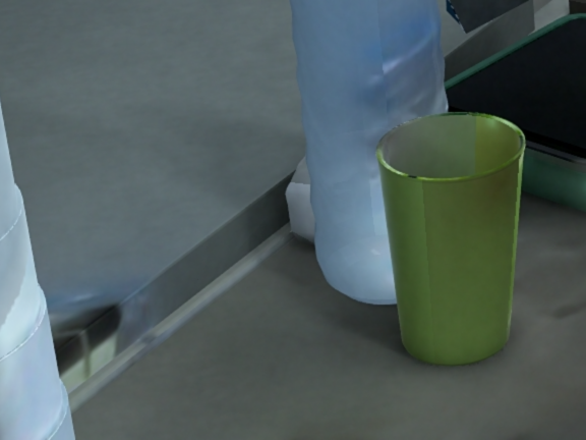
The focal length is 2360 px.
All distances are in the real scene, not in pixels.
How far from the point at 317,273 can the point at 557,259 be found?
0.14m

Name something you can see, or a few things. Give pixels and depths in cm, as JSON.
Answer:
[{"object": "green plastic cup", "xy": [449, 191], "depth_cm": 118.2}]

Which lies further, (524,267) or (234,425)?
(524,267)

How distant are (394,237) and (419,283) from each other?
0.03 meters

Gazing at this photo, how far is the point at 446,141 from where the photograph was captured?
124.9cm

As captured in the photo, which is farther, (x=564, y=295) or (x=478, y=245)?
(x=564, y=295)

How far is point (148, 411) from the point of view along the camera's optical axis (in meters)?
1.24

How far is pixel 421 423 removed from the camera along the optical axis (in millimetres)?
1201

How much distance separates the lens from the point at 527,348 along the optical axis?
1253mm

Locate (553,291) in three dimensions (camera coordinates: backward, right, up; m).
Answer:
(-1.302, 0.144, -0.039)

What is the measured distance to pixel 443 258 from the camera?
120.5cm

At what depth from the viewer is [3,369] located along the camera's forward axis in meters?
0.93

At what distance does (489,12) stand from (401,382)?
198 mm

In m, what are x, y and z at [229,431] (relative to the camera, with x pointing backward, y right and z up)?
(-1.212, -0.033, -0.108)

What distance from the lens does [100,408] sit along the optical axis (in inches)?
48.96

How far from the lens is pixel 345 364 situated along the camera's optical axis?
125.8 cm

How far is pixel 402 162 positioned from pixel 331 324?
0.11 metres
